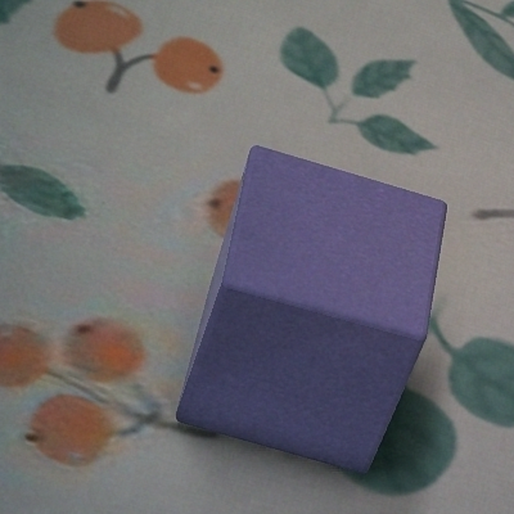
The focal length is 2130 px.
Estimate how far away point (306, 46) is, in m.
0.658
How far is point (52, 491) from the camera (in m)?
0.505
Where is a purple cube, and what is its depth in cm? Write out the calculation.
Position in the image: (300, 378)
Opposite edges: (277, 449), (358, 175)
Span in the image = √((358 − 277)² + (449 − 175)²) = 286 px
Physical span ≈ 7.2 cm
Depth = focal length × physical span ÷ span in the image = 2130 × 7.2 ÷ 286 = 53.6 cm
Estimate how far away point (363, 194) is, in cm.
53.4
